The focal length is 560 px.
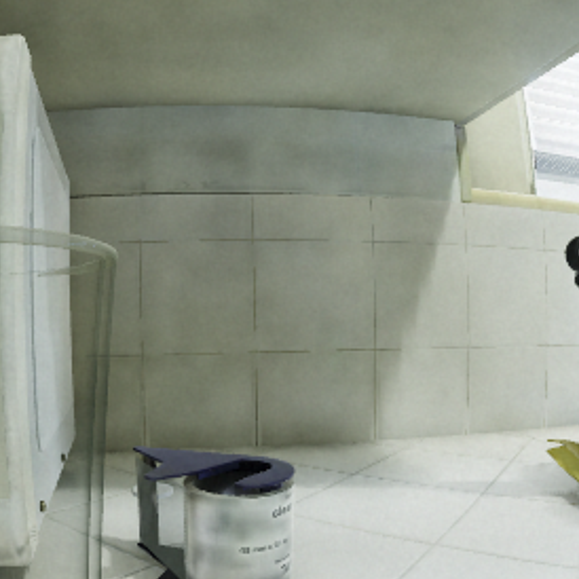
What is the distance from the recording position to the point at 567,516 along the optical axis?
31.5cm

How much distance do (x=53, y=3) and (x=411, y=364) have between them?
1.523 feet

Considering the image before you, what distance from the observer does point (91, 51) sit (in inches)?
16.00

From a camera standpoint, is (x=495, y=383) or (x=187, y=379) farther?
(x=495, y=383)

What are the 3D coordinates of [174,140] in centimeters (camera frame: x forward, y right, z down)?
(54.4, -11.1, -15.1)

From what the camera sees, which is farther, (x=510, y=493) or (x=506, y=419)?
(x=506, y=419)

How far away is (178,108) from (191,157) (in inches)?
2.14

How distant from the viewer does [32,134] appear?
27.2 centimetres

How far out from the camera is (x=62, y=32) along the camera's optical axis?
0.37 metres

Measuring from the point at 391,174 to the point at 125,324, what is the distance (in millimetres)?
315

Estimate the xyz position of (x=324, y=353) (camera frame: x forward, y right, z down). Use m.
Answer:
(0.559, 0.035, 0.064)

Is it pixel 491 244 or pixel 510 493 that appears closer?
pixel 510 493

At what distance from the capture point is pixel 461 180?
604mm

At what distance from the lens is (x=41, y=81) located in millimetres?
446

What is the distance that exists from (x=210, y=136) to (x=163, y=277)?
0.15 metres

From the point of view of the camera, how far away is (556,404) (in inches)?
24.15

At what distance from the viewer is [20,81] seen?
0.23 m

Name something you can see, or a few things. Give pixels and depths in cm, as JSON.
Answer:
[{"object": "small container", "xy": [229, 520], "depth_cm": 21.3}]
